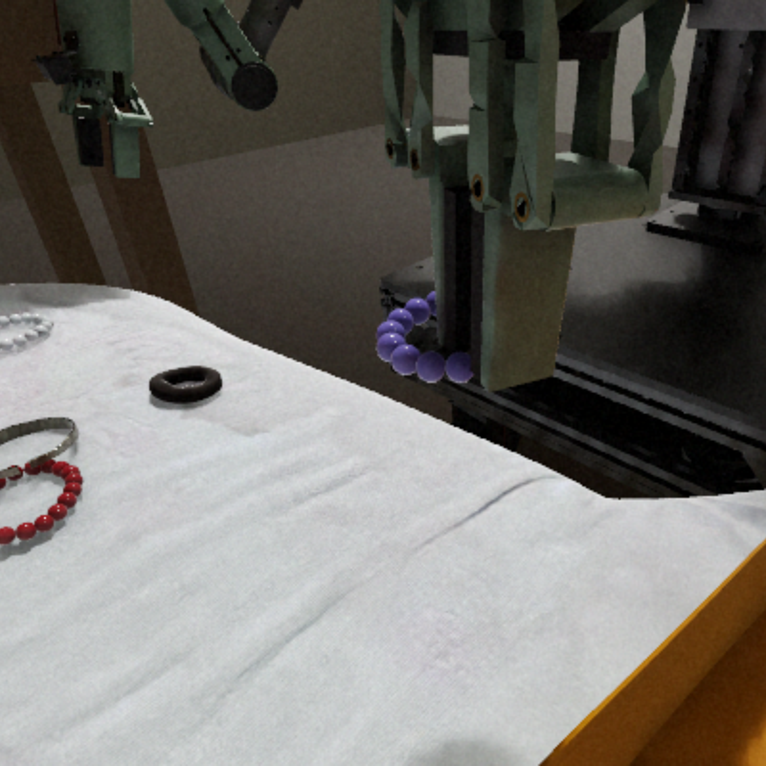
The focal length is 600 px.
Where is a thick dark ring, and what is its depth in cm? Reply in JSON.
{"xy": [163, 385], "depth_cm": 41.5}
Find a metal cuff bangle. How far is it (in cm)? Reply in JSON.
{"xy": [35, 428], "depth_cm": 38.7}
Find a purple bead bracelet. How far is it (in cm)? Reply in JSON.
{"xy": [433, 370], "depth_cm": 18.2}
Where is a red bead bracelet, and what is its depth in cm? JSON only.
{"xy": [75, 479], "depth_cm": 33.6}
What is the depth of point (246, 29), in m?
0.795
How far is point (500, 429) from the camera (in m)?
0.877
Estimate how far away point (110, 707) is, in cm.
24.1
